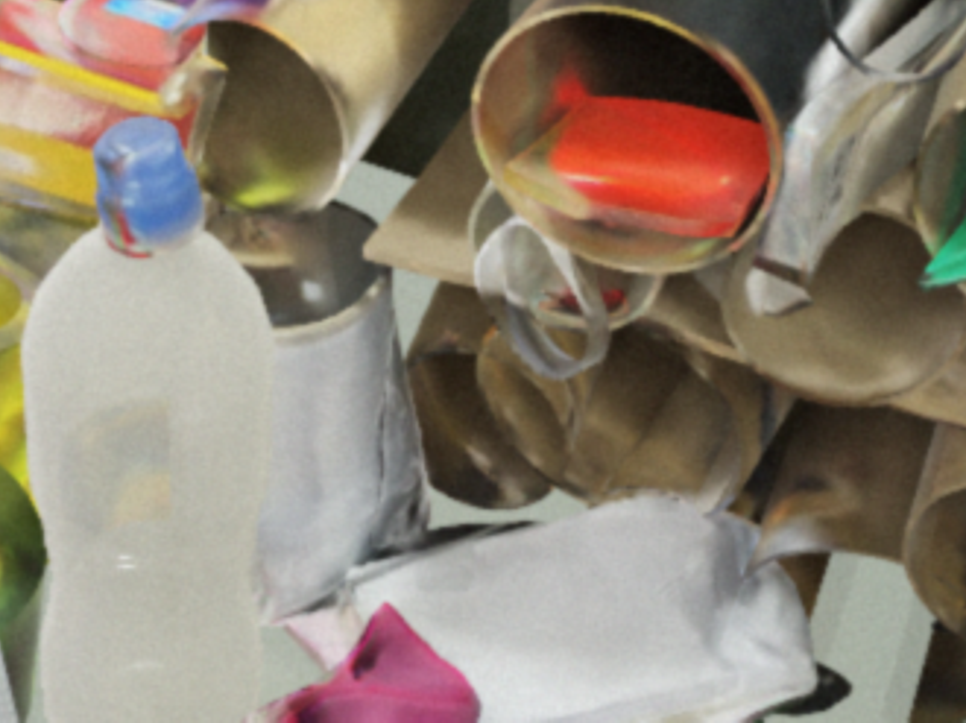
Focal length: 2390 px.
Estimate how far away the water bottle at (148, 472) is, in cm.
76.0
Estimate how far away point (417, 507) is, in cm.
90.4
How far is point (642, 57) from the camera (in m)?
0.730
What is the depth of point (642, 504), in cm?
87.8
